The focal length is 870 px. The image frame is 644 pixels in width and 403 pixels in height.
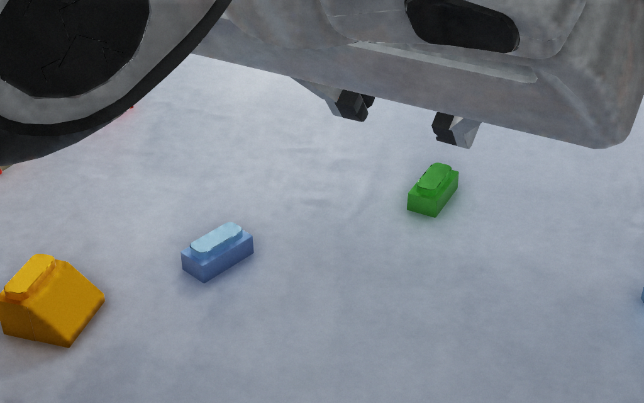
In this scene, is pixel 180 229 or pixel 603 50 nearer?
pixel 603 50

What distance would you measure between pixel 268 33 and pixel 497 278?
184 mm

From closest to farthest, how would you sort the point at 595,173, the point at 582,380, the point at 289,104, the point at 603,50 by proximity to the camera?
1. the point at 603,50
2. the point at 582,380
3. the point at 595,173
4. the point at 289,104

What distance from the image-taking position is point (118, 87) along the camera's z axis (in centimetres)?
18.1

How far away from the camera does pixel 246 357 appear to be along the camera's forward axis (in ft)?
1.171

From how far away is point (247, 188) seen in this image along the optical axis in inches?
18.19

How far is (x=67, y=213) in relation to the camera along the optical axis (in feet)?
1.458

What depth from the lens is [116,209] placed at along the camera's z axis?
447 mm

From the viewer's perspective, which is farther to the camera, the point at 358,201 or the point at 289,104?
the point at 289,104

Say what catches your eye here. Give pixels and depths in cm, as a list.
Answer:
- green toy brick (436, 189): 43.5 cm
- orange toy brick (51, 316): 36.0 cm

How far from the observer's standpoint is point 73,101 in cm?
17.6

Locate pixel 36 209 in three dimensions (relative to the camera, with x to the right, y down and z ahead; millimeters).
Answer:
(-147, 4, 447)

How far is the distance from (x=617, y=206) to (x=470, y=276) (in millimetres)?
100

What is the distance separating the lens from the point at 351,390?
34.2cm

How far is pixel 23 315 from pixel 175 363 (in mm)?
66

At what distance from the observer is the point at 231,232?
0.405 metres

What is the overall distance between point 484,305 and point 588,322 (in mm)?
44

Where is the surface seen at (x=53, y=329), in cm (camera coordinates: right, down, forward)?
(-11.0, 5.3, 35.8)
